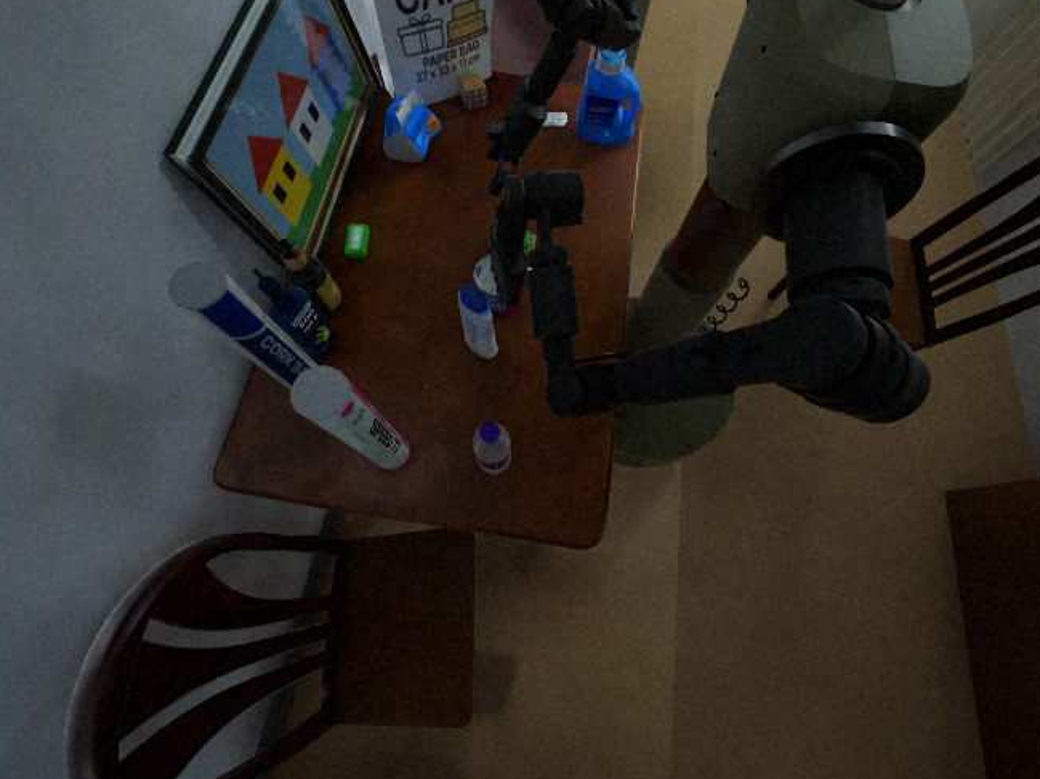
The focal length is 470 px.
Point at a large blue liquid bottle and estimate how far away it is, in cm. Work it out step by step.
Position in the image: (604, 74)
Opposite edges: (583, 89), (639, 103)
Size in pixels = √((639 − 583)² + (103 − 89)²) = 58 px
Physical size ≈ 14.3 cm
Distance from the camera = focal length × physical size / size in pixels = 470 × 14.3 / 58 = 115.9 cm
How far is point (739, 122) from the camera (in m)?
0.57
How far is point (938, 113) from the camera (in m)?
0.46
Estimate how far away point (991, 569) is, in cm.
161.4
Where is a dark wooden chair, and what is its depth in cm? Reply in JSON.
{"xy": [422, 675], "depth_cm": 113.4}
